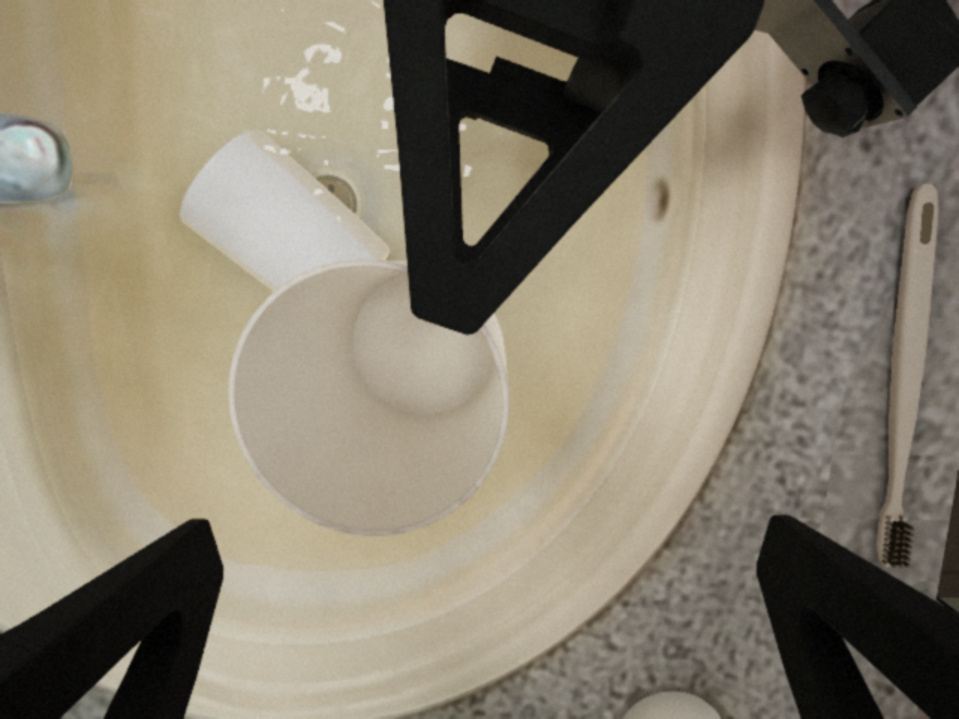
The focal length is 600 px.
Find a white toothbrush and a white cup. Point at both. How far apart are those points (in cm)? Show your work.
White toothbrush: pixel (905, 403), depth ≈ 28.1 cm
White cup: pixel (252, 183), depth ≈ 29.7 cm
Difference in the image plane ≈ 32.8 cm
Depth difference = 29.7 − 28.1 = 1.6 cm
Straight-line distance = √(difference in the image plane² + depth difference²) = √(32.8² + 1.6²) = 32.8 cm
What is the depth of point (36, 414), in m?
0.290
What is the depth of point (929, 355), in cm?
28.5
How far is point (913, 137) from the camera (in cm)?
26.7
